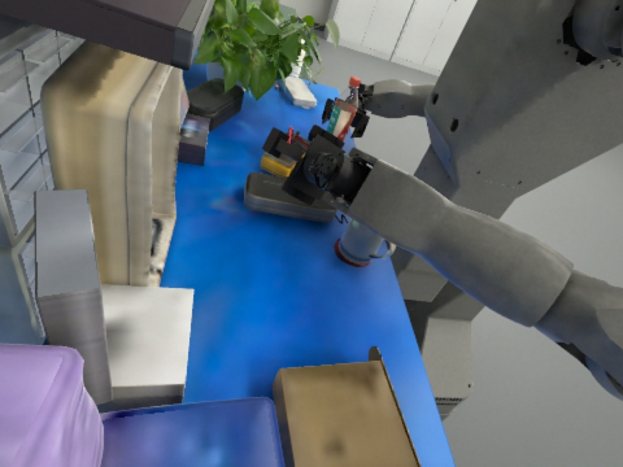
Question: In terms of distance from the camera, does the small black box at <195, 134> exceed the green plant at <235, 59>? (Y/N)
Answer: N

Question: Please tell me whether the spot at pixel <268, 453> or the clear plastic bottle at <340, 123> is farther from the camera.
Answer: clear plastic bottle at <340, 123>

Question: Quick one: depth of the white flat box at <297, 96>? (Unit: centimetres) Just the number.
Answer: 130.8

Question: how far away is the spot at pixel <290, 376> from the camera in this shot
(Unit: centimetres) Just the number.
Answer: 53.1

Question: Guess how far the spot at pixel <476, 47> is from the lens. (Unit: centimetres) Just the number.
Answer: 68.3

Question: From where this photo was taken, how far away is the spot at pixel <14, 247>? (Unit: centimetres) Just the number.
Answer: 40.3

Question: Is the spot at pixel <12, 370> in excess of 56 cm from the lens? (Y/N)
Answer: N

